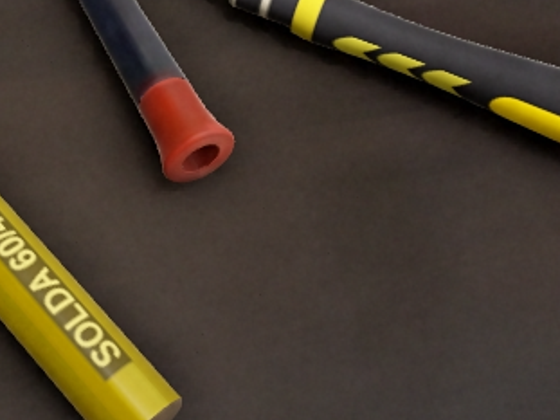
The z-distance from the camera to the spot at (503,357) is 182 mm.
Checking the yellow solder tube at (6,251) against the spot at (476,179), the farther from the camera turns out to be the spot at (476,179).
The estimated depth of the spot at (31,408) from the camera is 164 mm.
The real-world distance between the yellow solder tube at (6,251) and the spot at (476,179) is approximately 103 mm.
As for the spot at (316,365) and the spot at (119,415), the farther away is the spot at (316,365).
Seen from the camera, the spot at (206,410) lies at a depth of 168 mm.
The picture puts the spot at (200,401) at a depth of 169 mm.
